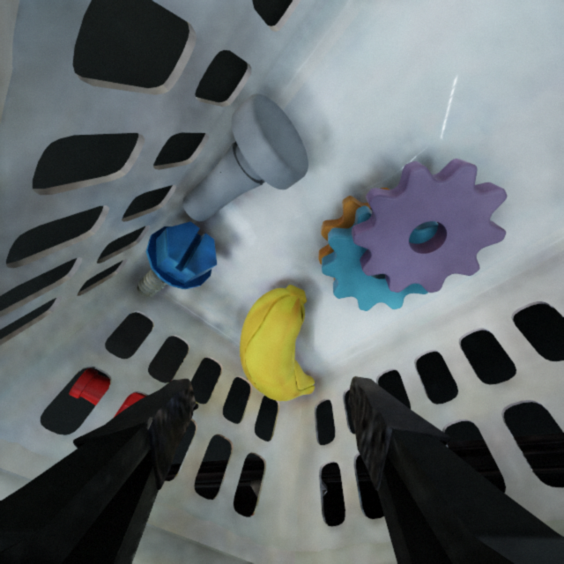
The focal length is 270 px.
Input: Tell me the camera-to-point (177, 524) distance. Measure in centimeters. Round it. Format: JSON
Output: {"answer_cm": 12}
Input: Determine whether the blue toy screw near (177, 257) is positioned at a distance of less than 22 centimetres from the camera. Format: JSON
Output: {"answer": true}
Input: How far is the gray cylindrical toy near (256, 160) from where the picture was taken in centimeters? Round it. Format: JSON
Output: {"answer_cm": 9}
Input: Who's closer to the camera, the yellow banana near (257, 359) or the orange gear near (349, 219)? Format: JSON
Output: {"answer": "orange gear"}
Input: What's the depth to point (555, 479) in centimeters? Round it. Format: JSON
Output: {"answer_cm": 21}
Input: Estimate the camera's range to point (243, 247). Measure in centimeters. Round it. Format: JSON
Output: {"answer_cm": 15}
